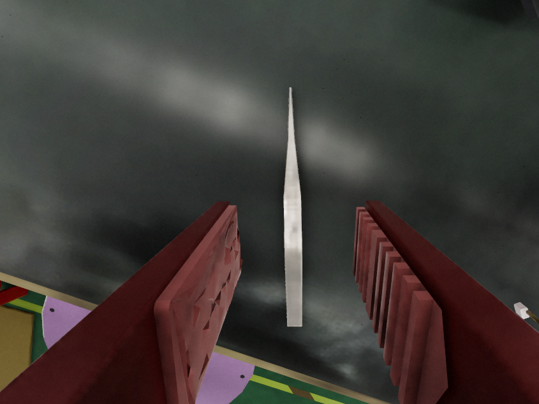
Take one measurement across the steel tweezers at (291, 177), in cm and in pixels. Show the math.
Physical size ~ 12.3 cm
Endpoints: (290, 87), (294, 326)
Size in the image = sqrt((294 - 290)**2 + (326 - 87)**2) = 239 px
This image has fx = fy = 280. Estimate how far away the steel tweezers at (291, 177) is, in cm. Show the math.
Distance from the camera = focal length * physical size / size in the image = 280 * 12.3 / 239 = 14.4 cm
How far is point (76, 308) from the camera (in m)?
0.695
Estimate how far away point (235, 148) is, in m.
0.130
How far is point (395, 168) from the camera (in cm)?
13.2
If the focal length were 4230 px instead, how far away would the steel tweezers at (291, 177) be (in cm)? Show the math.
Distance from the camera = focal length * physical size / size in the image = 4230 * 12.3 / 239 = 217.7 cm
